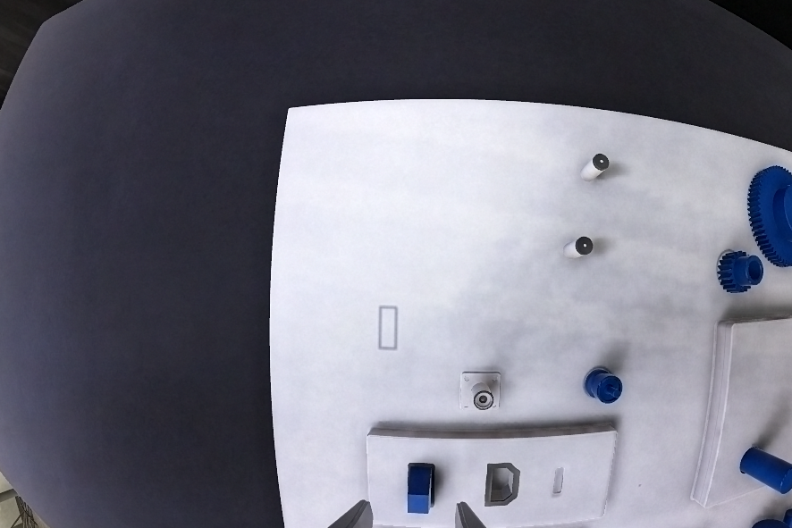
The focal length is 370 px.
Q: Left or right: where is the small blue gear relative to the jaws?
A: Right.
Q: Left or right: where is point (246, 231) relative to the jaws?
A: Left.
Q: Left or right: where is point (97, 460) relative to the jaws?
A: Left.
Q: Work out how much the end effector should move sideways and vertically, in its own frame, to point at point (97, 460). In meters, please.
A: 0.246 meters left, then 0.092 meters down.
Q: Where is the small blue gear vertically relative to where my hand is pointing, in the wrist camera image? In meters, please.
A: 0.049 meters up.
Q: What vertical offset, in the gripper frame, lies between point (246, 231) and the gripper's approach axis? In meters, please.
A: 0.056 meters up.
